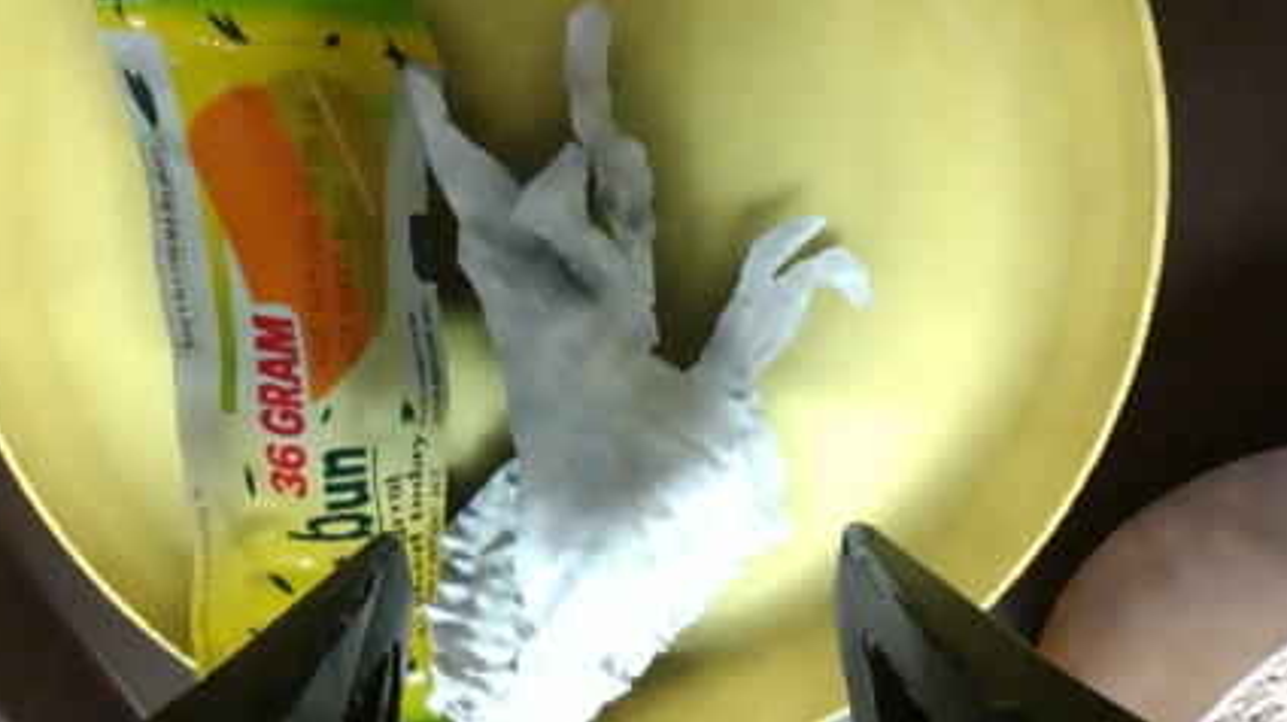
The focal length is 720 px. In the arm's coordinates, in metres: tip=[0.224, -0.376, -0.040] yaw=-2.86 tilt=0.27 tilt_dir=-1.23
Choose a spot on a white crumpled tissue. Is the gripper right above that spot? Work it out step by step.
White crumpled tissue: pixel (532, 596)
Where the gripper would land: (614, 531)
Error right in the picture ≈ -0.014 m
Error up in the picture ≈ -0.012 m
Picture right, in the arm's axes = (cos(yaw), sin(yaw)) = (cos(-2.86), sin(-2.86)) = (-0.961, -0.278)
Picture up, in the arm's axes = (-sin(yaw), cos(yaw)) = (0.278, -0.961)
Move = error right × picture right + error up × picture up = -0.014 × (-0.961, -0.278) + (-0.012) × (0.278, -0.961) = (0.010, 0.015) m
New position = tip + move = (0.224, -0.376) + (0.010, 0.015) = (0.234, -0.361) m
Length of the move = √(0.010² + 0.015²) = 0.018 m
Lined up (within 0.02 m)? 0.018 < 0.02, so yes
